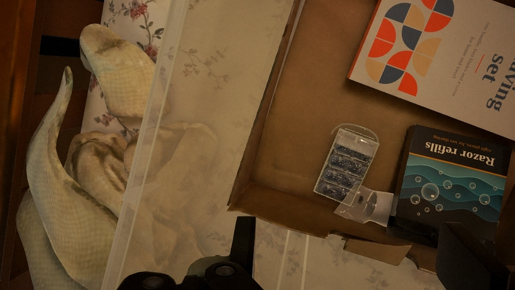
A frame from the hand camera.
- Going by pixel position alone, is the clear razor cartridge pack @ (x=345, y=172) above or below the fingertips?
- above
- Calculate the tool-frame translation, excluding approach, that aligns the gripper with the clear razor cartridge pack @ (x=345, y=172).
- right by 5.5 cm, then down by 6.7 cm
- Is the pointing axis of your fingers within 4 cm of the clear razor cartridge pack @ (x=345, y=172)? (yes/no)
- no
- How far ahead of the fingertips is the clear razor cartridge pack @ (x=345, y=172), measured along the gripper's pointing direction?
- approximately 29.2 cm
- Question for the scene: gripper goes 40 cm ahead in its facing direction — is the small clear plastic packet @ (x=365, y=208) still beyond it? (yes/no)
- no
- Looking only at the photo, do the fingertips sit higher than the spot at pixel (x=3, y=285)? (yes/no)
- yes
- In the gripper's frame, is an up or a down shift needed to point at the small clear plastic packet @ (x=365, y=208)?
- down
